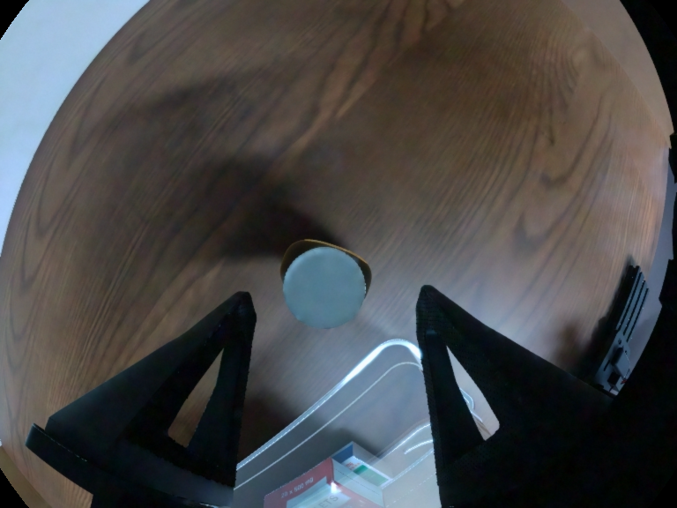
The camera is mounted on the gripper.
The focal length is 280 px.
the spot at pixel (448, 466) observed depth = 0.063 metres
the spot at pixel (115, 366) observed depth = 0.205 metres
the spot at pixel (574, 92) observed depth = 0.219 metres
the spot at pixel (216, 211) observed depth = 0.208 metres
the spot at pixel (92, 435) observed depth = 0.027 metres
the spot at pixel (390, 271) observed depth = 0.213 metres
